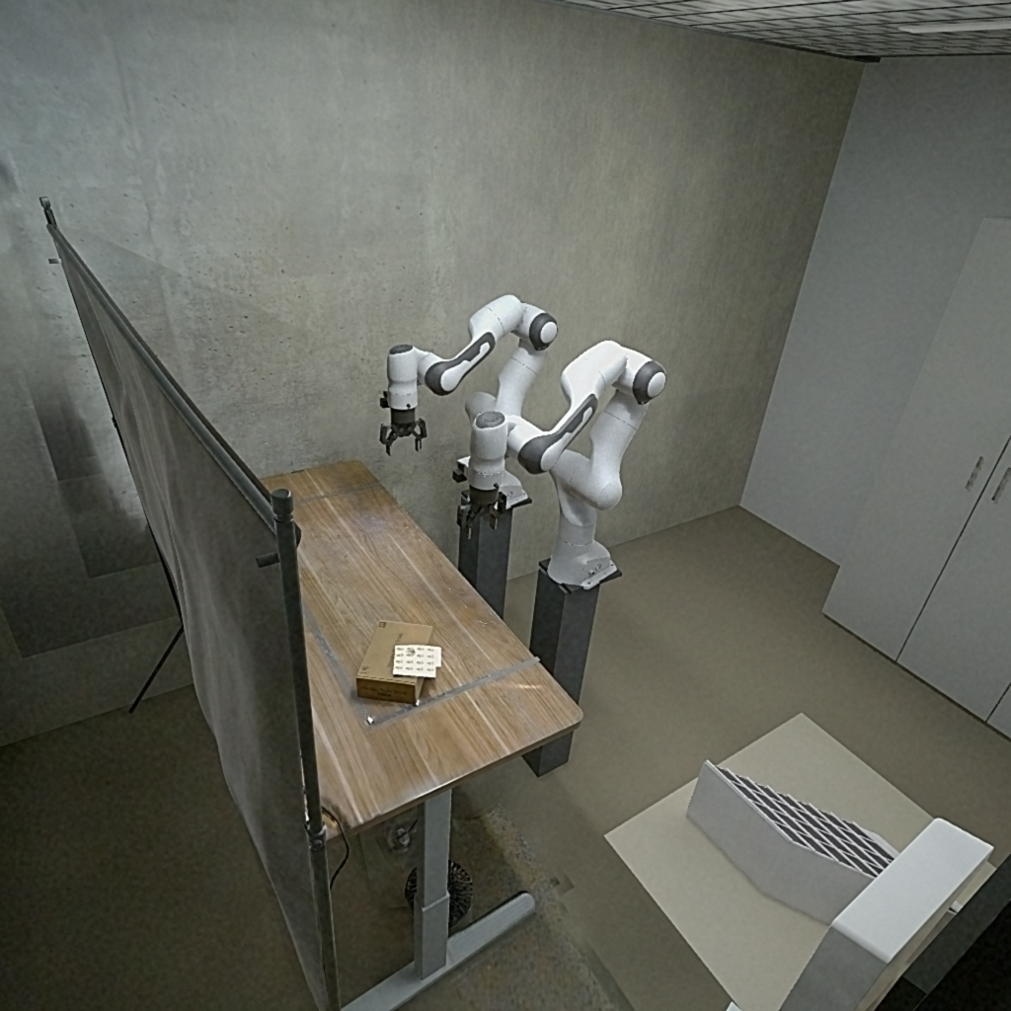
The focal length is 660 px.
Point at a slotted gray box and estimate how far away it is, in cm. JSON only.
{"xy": [842, 862], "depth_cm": 191.1}
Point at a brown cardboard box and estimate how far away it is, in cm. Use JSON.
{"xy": [376, 668], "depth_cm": 156.0}
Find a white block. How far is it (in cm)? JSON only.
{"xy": [886, 918], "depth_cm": 149.9}
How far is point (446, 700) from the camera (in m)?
1.584
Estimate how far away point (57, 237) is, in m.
1.576
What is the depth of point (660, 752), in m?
2.561
